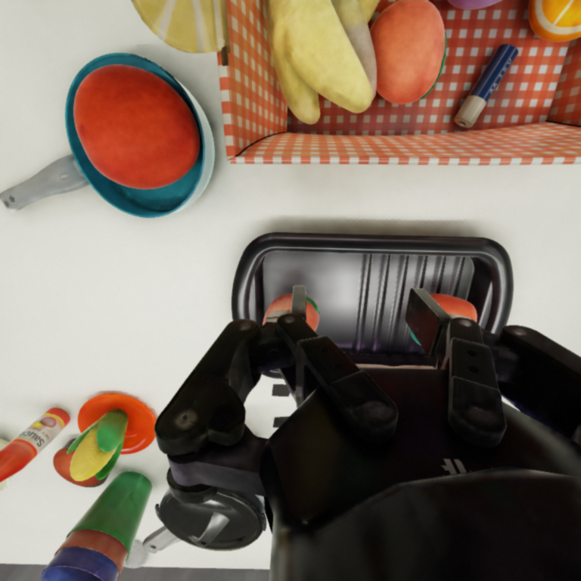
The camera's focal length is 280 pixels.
my fingertips and the red plush fruit near (152, 144), less than 40 cm apart? Write 1 for yes and 0 for no. -> 1
my fingertips and the red sauce bottle near (48, 430), less than 31 cm apart? Write 1 for yes and 0 for no. -> 0
my fingertips and the red toy fruit near (404, 80), less than 7.7 cm apart? Write 1 for yes and 0 for no. -> 0
my fingertips and the toy corn, less than 70 cm apart? Write 1 for yes and 0 for no. -> 1
my fingertips and the spot at pixel (111, 141), less than 11 cm apart? Write 1 for yes and 0 for no. -> 0
my fingertips and the yellow plush banana, less than 20 cm apart? Write 1 for yes and 0 for no. -> 1
For the next grasp on the battery, shift left or shift right? -> Right.
Fingertips to the spot at pixel (359, 11), what's the distance? -> 16.7 cm.
